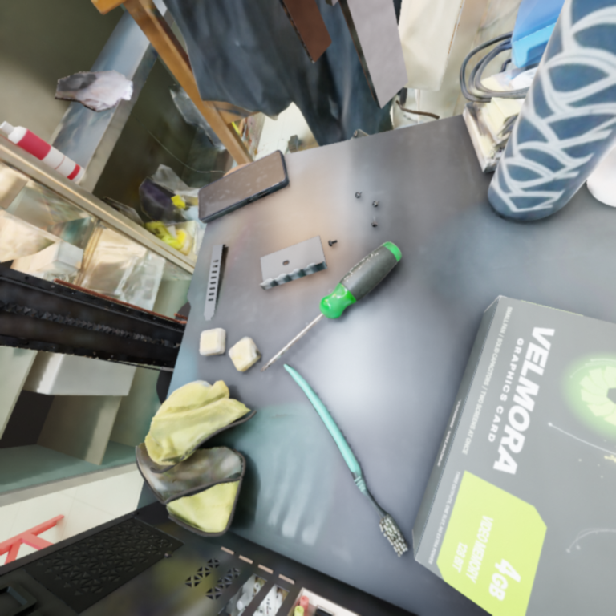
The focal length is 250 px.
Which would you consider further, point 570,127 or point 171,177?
point 171,177

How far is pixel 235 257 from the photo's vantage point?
0.389 m

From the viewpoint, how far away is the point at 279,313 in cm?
33.1

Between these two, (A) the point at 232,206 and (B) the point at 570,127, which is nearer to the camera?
(B) the point at 570,127

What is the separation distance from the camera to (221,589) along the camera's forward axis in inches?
7.67

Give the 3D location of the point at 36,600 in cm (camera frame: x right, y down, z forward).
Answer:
(-17.3, 18.7, 16.2)

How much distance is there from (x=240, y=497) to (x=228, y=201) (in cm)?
41.0

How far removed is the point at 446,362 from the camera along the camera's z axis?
24.9cm

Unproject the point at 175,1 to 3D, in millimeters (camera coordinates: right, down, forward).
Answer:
(-284, -657, 544)

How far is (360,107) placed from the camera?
0.625 meters

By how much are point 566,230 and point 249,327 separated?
0.359 meters

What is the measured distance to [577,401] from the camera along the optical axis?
17.5 cm

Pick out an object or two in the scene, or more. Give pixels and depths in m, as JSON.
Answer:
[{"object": "coiled black cable", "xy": [520, 94], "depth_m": 0.249}, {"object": "phone", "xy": [227, 194], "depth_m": 0.424}, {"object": "crumpled yellow fabric", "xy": [177, 472], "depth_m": 0.271}]

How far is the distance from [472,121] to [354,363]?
323 millimetres

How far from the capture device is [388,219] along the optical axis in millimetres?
320

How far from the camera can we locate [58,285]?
1.748ft

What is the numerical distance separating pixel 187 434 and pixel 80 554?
108 millimetres

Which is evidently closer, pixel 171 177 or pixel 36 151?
pixel 36 151
